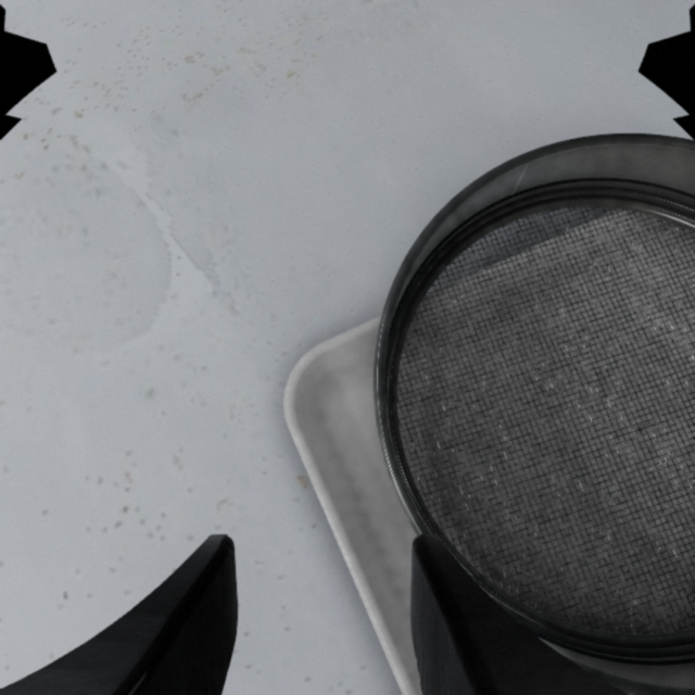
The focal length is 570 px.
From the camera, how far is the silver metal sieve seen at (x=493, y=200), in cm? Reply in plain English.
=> The distance between the lens and the silver metal sieve seen at (x=493, y=200) is 25.1 centimeters.
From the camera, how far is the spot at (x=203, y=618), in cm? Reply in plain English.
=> The distance between the lens and the spot at (x=203, y=618) is 10.0 centimeters.
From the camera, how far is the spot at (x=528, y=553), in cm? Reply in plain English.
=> The distance between the lens and the spot at (x=528, y=553) is 23.7 centimeters.
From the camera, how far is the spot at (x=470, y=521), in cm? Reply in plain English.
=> The distance between the lens and the spot at (x=470, y=521) is 24.2 centimeters.
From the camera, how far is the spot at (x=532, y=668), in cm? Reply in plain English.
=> The distance between the lens and the spot at (x=532, y=668) is 7.6 centimeters.
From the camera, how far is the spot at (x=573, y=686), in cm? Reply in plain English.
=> The distance between the lens and the spot at (x=573, y=686) is 7.1 centimeters.
